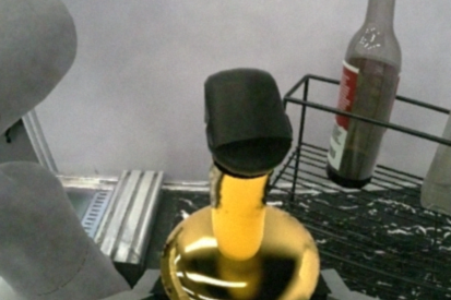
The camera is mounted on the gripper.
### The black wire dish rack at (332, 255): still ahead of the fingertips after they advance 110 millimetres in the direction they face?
yes

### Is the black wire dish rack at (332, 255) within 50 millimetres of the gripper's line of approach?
no

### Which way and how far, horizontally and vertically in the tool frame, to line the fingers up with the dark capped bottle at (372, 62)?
The in-plane displacement from the gripper axis to the dark capped bottle at (372, 62) amounts to 12 centimetres to the right and 12 centimetres up.

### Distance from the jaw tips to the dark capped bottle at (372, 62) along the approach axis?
Still 18 centimetres.

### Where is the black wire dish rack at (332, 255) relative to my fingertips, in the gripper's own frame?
It's 8 centimetres to the right, 6 centimetres down and 15 centimetres forward.

